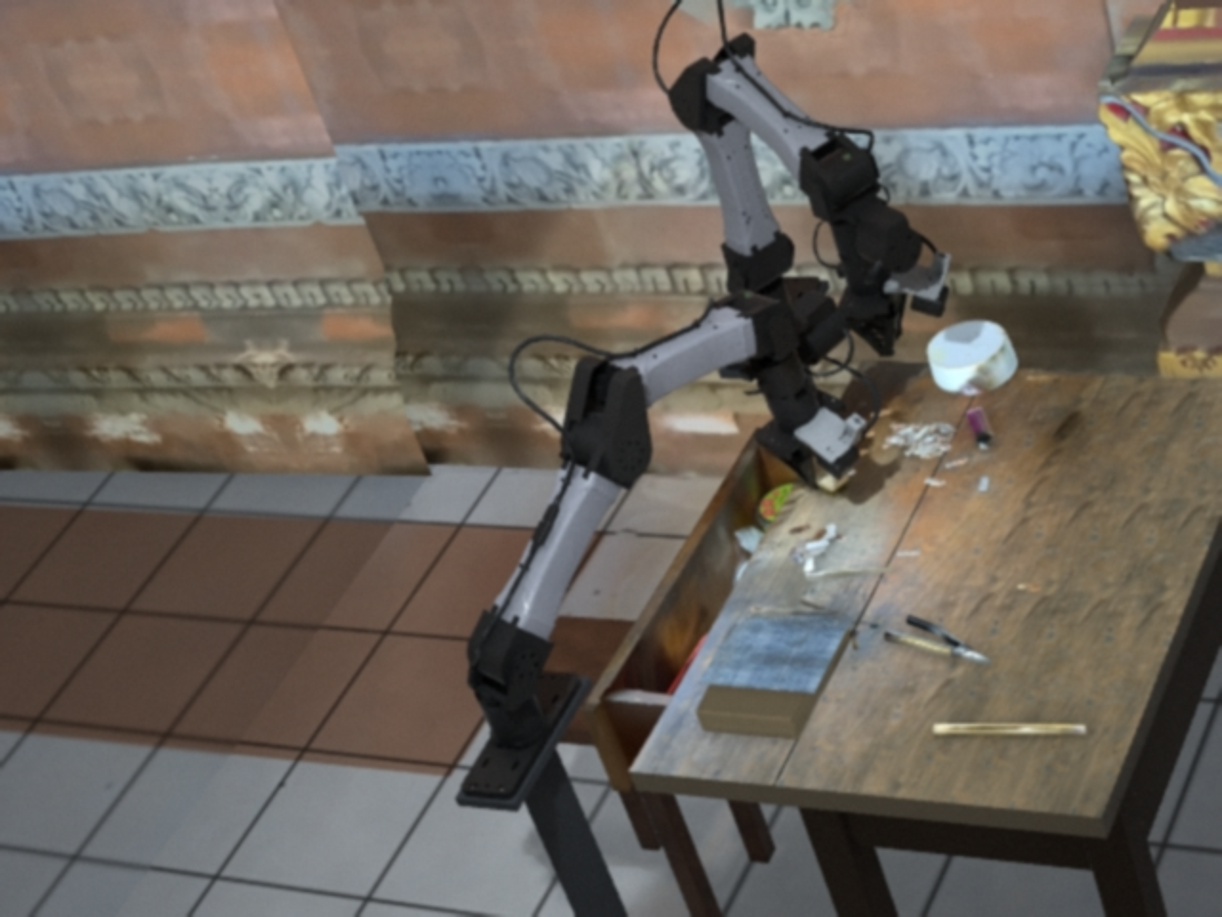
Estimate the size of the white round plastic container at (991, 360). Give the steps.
Real size ≈ 10.5 cm
Edges: (931, 370), (1011, 344)
Size in pixels = √((1011 - 931)² + (370 - 344)²) = 84 px
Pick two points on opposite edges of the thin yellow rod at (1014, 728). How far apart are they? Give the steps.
Real size ≈ 16.8 cm
Edges: (934, 728), (1087, 728)
Size in pixels = 1087 - 934 = 153 px
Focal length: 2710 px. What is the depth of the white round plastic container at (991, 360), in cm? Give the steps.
Distance from the camera = focal length · real size / size in pixels = 2710 · 10.5 / 84 = 338.8 cm
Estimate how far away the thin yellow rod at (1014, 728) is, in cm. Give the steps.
Distance from the camera = focal length · real size / size in pixels = 2710 · 16.8 / 153 = 297.6 cm
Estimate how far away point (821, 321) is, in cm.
323.9
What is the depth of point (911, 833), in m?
3.06
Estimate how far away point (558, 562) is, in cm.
306.7
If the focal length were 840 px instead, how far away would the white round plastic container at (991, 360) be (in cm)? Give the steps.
Distance from the camera = focal length · real size / size in pixels = 840 · 10.5 / 84 = 105.0 cm
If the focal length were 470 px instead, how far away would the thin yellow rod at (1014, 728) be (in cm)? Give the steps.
Distance from the camera = focal length · real size / size in pixels = 470 · 16.8 / 153 = 51.6 cm
